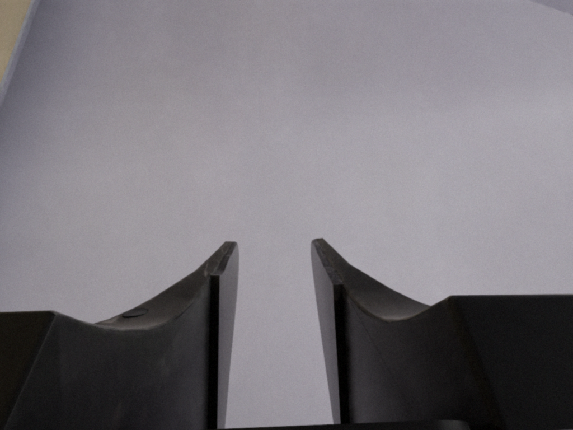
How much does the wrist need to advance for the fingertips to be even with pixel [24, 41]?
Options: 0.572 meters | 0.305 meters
0.305 meters
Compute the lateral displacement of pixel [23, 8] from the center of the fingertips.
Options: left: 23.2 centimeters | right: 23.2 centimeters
left: 23.2 centimeters
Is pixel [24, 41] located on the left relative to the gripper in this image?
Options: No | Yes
Yes
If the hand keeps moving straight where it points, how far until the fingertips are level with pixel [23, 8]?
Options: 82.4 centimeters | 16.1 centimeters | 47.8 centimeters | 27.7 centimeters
27.7 centimeters
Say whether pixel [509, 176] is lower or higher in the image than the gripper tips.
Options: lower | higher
higher
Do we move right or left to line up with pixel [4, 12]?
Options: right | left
left
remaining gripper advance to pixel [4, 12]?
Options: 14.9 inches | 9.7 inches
9.7 inches
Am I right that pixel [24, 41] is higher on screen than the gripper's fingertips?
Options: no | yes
yes
